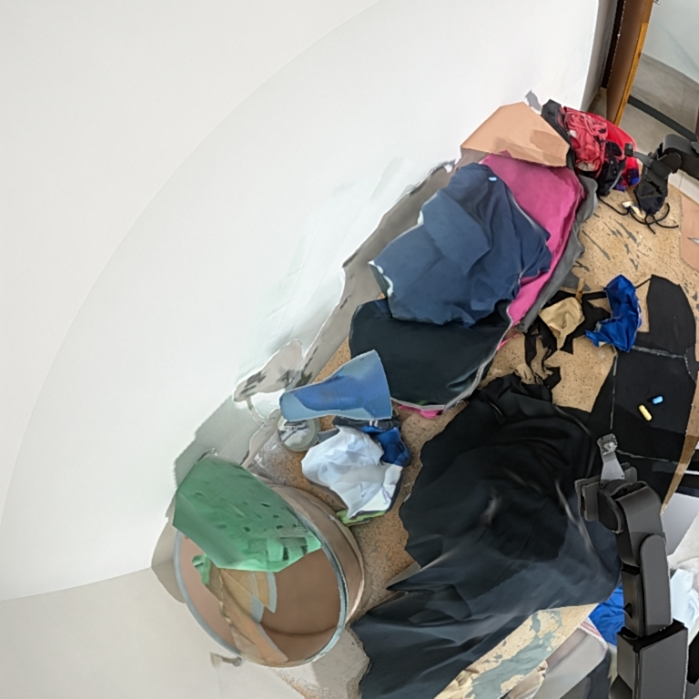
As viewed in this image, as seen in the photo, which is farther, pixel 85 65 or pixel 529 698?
pixel 529 698

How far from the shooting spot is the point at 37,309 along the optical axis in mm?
266

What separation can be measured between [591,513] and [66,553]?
0.991 meters

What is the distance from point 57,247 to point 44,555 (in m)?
0.619

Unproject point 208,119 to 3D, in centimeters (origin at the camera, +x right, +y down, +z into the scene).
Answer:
(-15.0, -24.6, 29.9)

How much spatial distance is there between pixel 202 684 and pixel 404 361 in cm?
94.1

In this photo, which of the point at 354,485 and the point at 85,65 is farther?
the point at 354,485

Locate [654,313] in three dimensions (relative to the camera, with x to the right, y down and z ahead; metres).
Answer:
(0.747, -0.088, 0.629)

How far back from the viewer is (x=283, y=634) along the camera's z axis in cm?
69.9

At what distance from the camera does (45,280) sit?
0.851 ft

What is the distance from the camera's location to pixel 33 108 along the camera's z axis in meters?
0.155

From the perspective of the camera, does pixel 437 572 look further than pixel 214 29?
Yes

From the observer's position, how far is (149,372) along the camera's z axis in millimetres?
454

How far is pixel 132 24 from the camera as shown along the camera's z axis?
16.8 cm

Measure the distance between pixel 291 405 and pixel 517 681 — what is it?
88.4 centimetres

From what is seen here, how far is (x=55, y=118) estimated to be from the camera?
17.8 cm

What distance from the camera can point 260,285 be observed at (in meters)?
0.538
